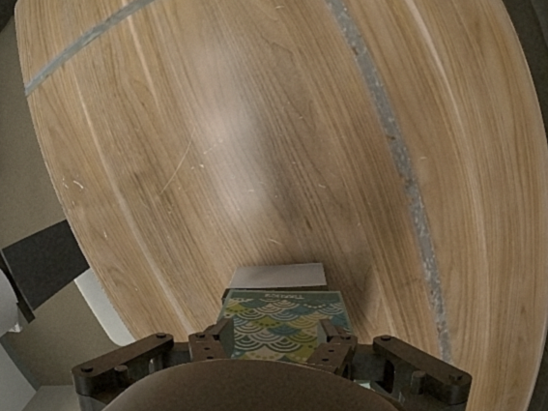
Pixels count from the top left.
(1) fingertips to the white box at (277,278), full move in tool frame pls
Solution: You'd move 0.3 centimeters left, 1.6 centimeters up and 16.2 centimeters forward.
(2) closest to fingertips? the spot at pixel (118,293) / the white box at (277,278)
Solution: Looks like the white box at (277,278).
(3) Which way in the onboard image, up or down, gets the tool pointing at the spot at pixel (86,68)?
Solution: Direction: up.
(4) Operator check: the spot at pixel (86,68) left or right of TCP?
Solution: Left, I think.
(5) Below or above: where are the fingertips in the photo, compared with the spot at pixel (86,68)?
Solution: The fingertips appear below the spot at pixel (86,68) in the photo.
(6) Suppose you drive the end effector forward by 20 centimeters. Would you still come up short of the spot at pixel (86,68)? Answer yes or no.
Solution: No.
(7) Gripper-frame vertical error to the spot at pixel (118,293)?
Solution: For the arm to point straight at the spot at pixel (118,293), its up/down shift in the tool frame is 2.6 centimeters down.
